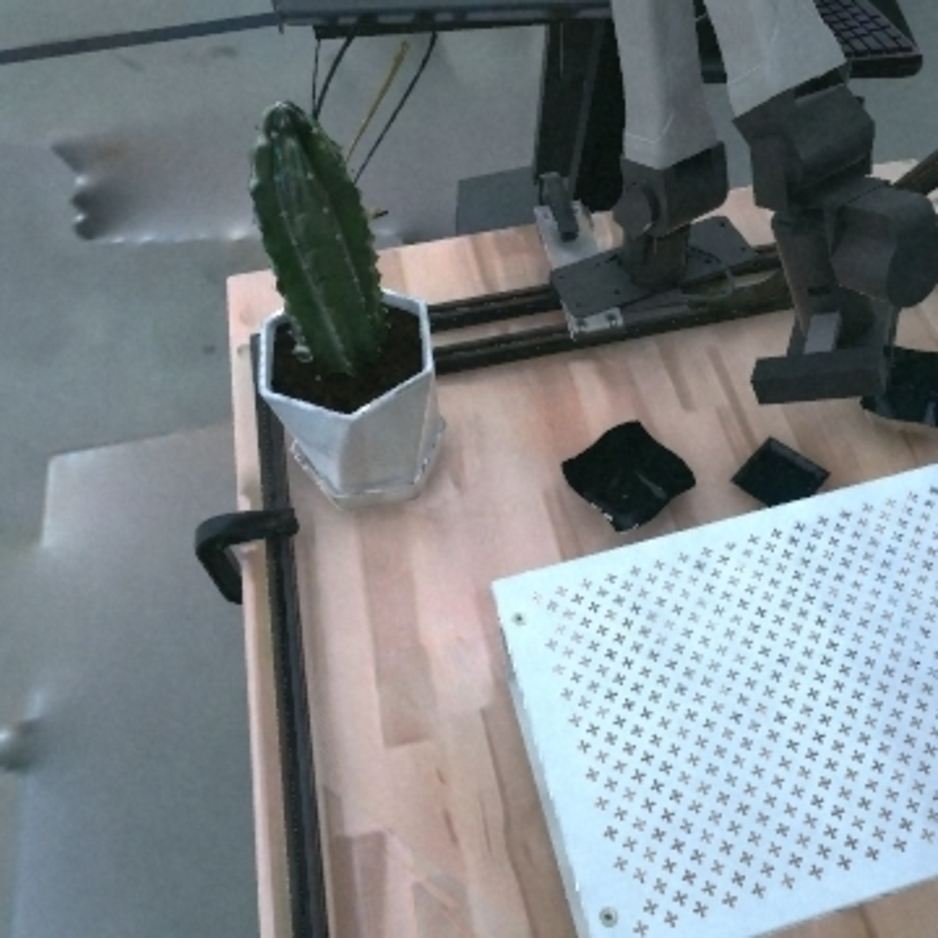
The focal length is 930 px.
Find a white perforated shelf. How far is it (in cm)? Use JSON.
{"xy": [558, 756], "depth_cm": 51.5}
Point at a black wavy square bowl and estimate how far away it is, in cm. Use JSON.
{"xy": [931, 412], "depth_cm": 83.4}
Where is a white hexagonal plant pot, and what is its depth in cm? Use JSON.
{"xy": [326, 371], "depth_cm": 69.9}
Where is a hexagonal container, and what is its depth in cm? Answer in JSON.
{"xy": [405, 493], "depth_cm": 78.0}
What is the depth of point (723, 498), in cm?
78.9
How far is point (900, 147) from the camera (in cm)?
235.6
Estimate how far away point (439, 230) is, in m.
2.22
